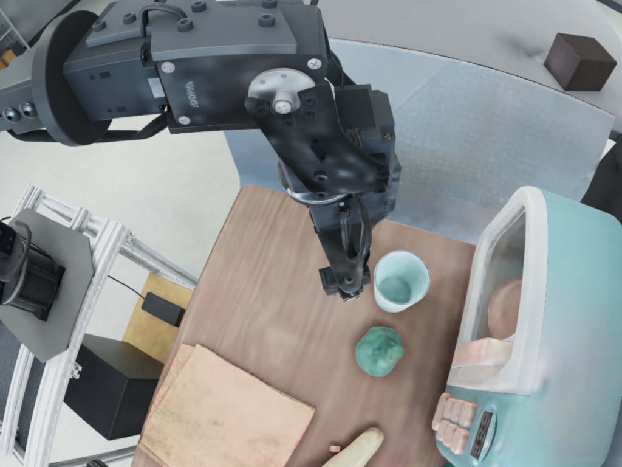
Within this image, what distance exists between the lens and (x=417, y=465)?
0.256 m

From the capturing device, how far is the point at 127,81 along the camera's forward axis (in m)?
0.082

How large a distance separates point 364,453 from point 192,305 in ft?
0.809

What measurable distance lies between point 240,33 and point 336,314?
0.297 m

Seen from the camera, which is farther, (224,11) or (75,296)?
(75,296)

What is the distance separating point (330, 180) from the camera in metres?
0.125

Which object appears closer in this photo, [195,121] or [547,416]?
[195,121]

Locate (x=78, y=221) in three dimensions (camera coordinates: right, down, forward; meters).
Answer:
(-0.365, -0.020, 0.415)

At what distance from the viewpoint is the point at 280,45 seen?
71 mm

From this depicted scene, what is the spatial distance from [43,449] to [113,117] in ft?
1.670

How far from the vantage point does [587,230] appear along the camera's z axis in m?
0.176

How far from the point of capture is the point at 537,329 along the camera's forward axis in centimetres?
15.7

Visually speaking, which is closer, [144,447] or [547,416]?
[547,416]

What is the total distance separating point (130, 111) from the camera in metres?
0.094

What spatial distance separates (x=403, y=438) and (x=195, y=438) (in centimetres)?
21.9

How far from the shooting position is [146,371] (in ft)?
2.149

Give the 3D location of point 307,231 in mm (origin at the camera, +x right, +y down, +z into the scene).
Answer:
(-4, -2, 373)
